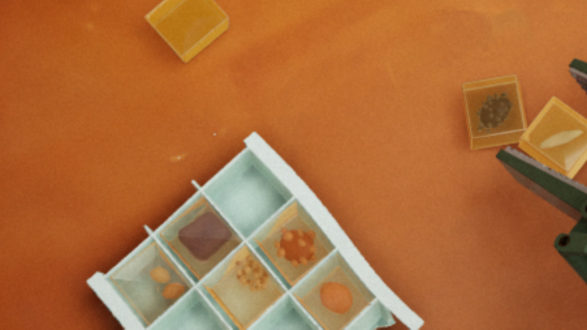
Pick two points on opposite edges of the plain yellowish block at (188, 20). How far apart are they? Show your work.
Physical size ~ 3.2 cm
Opposite edges: (164, 41), (213, 0)
Apparent size = sqrt((213 - 164)**2 + (41 - 0)**2) = 64 px
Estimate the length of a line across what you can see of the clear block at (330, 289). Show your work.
Physical size ~ 3.0 cm
Opposite edges: (315, 273), (355, 317)
Apparent size = sqrt((355 - 315)**2 + (317 - 273)**2) = 59 px
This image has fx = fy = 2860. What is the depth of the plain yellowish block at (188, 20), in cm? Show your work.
Depth = focal length * physical size / apparent size = 2860 * 3.2 / 64 = 143.0 cm
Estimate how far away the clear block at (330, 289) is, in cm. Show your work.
Depth = focal length * physical size / apparent size = 2860 * 3.0 / 59 = 145.4 cm
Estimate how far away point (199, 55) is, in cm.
144.2
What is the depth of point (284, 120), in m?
1.43
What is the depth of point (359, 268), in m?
1.38
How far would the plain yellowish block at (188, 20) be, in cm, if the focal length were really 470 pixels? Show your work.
Depth = focal length * physical size / apparent size = 470 * 3.2 / 64 = 23.5 cm
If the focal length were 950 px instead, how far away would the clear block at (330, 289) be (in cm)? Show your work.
Depth = focal length * physical size / apparent size = 950 * 3.0 / 59 = 48.3 cm
